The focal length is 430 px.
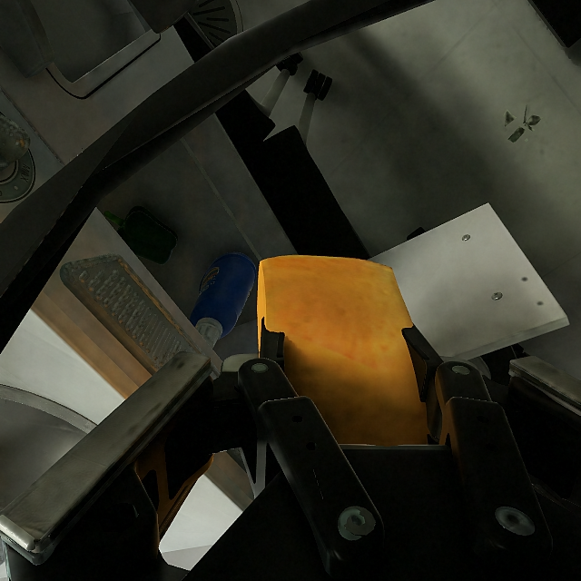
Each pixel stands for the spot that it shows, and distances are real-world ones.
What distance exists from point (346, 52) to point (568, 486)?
3.151ft

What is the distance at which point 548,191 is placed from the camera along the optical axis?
3.353 feet

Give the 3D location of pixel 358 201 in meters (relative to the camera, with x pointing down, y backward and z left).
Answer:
(-0.223, -1.083, -0.168)

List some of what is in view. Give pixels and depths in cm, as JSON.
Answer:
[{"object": "blue detergent bottle", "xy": [223, 292], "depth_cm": 41.6}, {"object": "green pepper", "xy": [146, 243], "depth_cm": 43.9}]

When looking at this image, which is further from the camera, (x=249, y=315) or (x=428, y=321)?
(x=249, y=315)

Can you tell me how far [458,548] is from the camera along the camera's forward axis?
0.071m

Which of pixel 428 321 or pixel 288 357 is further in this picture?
pixel 428 321

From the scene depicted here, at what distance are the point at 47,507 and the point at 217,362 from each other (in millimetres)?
258

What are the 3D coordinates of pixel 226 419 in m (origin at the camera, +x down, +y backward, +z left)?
(0.034, -0.115, 0.017)

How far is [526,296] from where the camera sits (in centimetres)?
31.7

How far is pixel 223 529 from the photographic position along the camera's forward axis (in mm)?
302

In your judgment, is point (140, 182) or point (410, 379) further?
point (140, 182)

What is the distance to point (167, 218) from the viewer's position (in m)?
0.465

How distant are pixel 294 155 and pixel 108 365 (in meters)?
0.443

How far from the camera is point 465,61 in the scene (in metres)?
0.888

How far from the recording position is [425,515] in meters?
0.077

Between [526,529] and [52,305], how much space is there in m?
0.206

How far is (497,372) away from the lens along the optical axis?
3.228 feet
